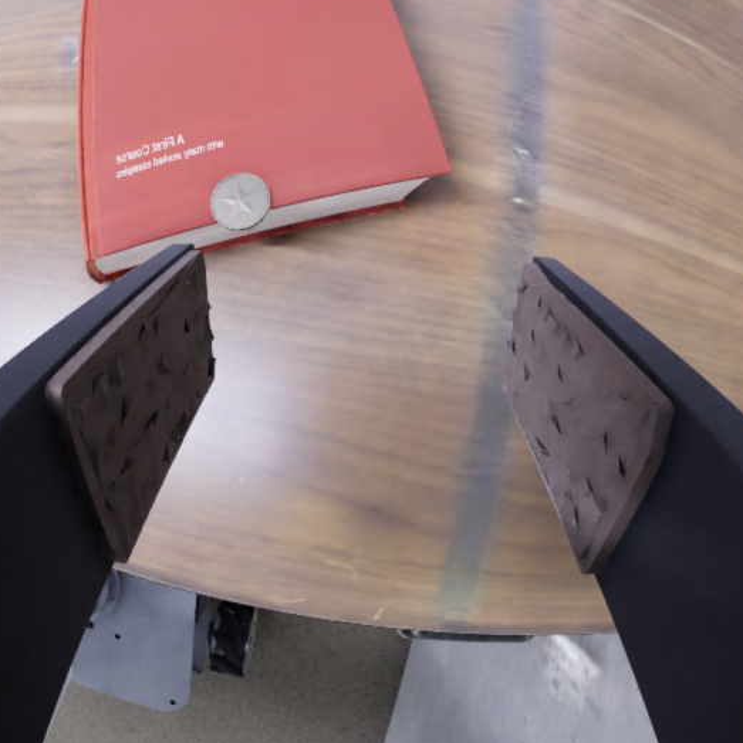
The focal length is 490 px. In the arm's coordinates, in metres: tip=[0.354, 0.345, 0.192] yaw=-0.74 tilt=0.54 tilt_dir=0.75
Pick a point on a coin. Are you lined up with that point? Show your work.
Coin: at (229, 209)
Going straight down, the gripper lands at: (342, 359)
Error right in the image ≈ -0.047 m
Error up in the image ≈ 0.055 m
Image right, in the arm's axes = (cos(yaw), sin(yaw)) = (cos(-0.74), sin(-0.74)) = (0.738, -0.674)
Image up, in the arm's axes = (-sin(yaw), cos(yaw)) = (0.674, 0.738)
Move = error right · image right + error up · image up = -0.047 · (0.738, -0.674) + 0.055 · (0.674, 0.738) = (0.002, 0.072) m
Target = tip + move = (0.354, 0.345) + (0.002, 0.072) = (0.356, 0.417) m
Distance to move = √(0.002² + 0.072²) = 0.072 m
Lined up (within 0.02 m)? 0.072 ≥ 0.02, so no
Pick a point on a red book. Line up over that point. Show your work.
Red book: at (313, 61)
Going straight down, the gripper lands at: (342, 359)
Error right in the image ≈ -0.020 m
Error up in the image ≈ 0.129 m
Image right, in the arm's axes = (cos(yaw), sin(yaw)) = (cos(-0.74), sin(-0.74)) = (0.738, -0.674)
Image up, in the arm's axes = (-sin(yaw), cos(yaw)) = (0.674, 0.738)
Move = error right · image right + error up · image up = -0.020 · (0.738, -0.674) + 0.129 · (0.674, 0.738) = (0.072, 0.109) m
Target = tip + move = (0.354, 0.345) + (0.072, 0.109) = (0.426, 0.454) m
Distance to move = √(0.072² + 0.109²) = 0.131 m
Lined up to begin with (within 0.02 m)? 0.131 ≥ 0.02, so no
